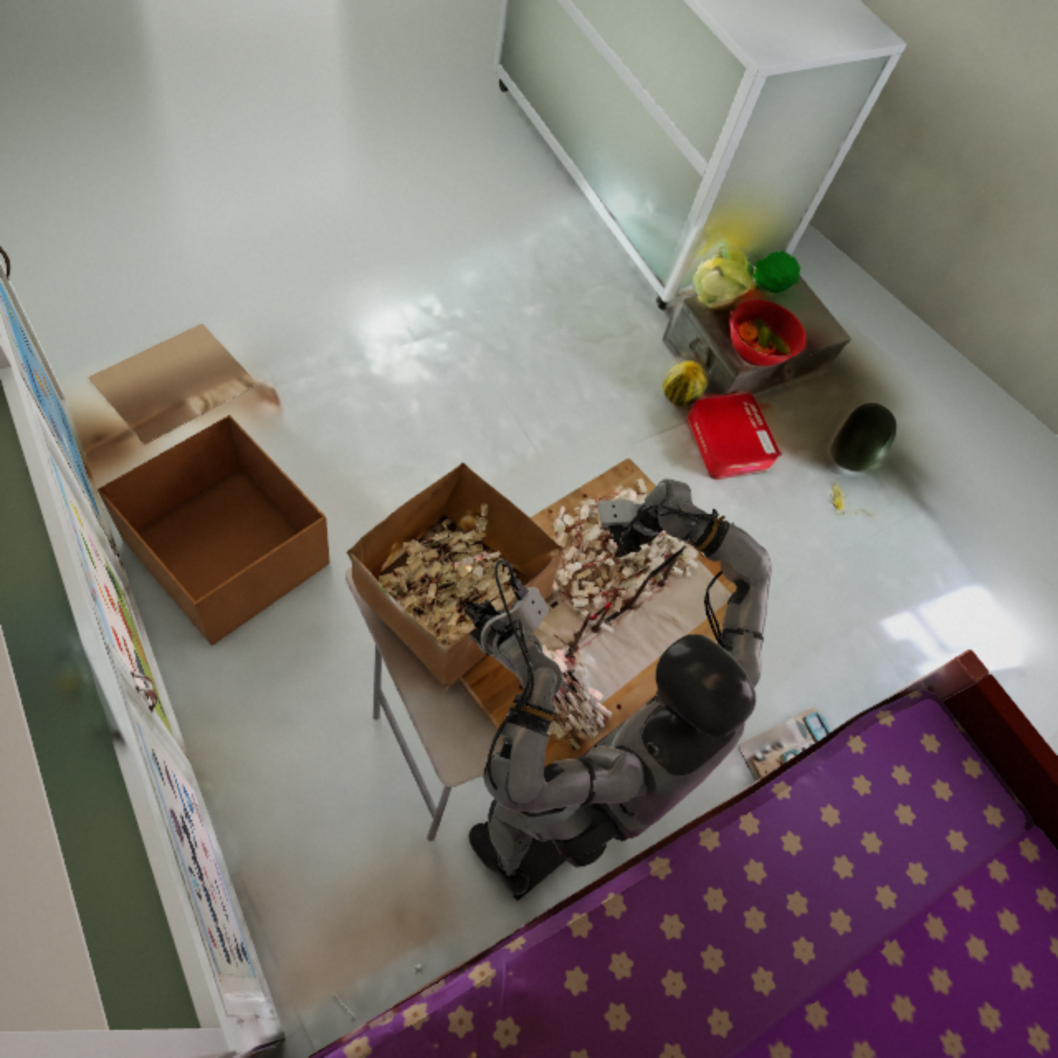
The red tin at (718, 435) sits 9.7 feet from the camera.
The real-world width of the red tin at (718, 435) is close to 0.9 feet.
